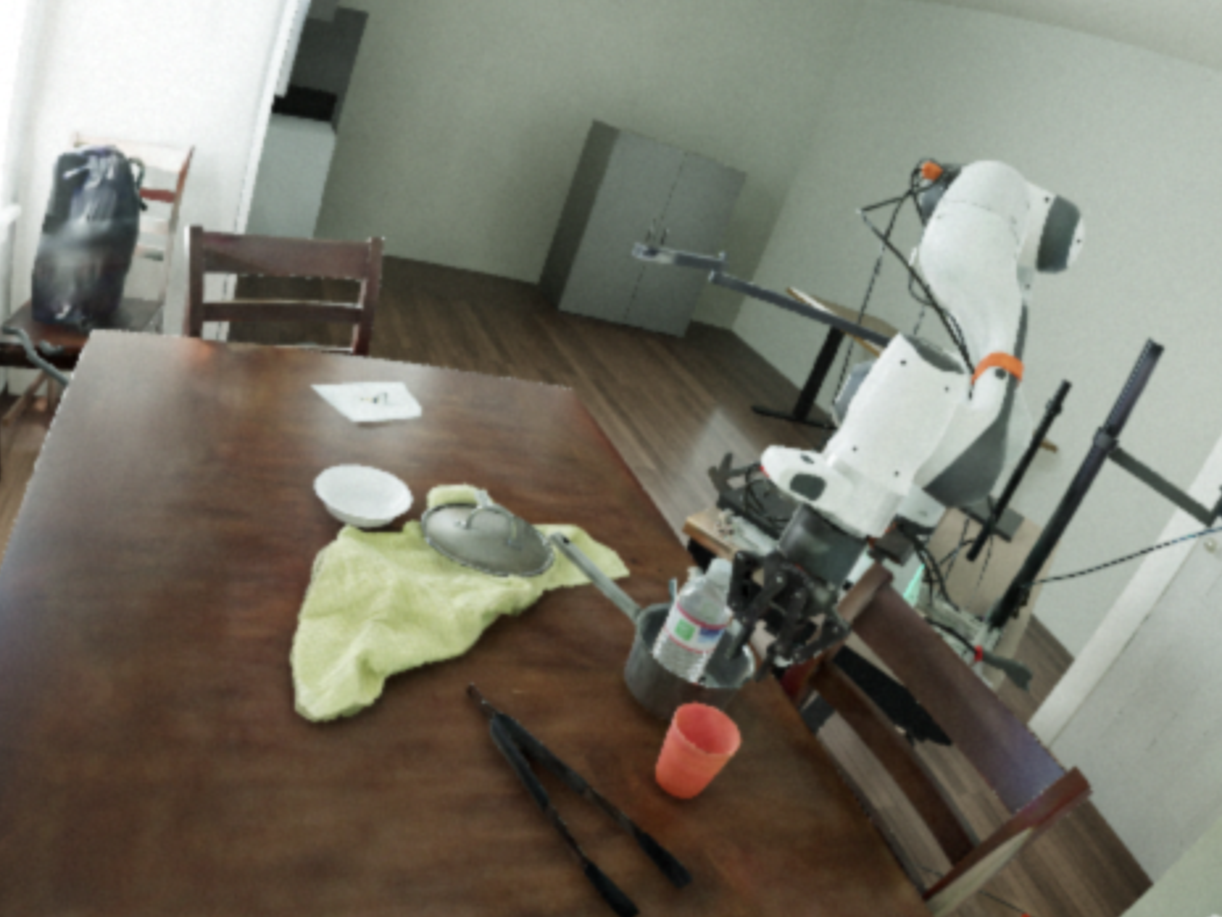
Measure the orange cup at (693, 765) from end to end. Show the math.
True size ≈ 10.3 cm
Endpoints: (681, 798), (714, 709)
Size in the image = √((714 − 681)² + (798 − 709)²) = 95 px
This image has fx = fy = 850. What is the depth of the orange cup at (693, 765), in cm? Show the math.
Depth = focal length × true size / size in the image = 850 × 10.3 / 95 = 92.2 cm
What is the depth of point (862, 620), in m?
1.095
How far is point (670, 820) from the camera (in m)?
0.869
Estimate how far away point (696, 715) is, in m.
0.911
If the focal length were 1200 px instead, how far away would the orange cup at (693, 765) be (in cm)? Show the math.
Depth = focal length × true size / size in the image = 1200 × 10.3 / 95 = 130.1 cm
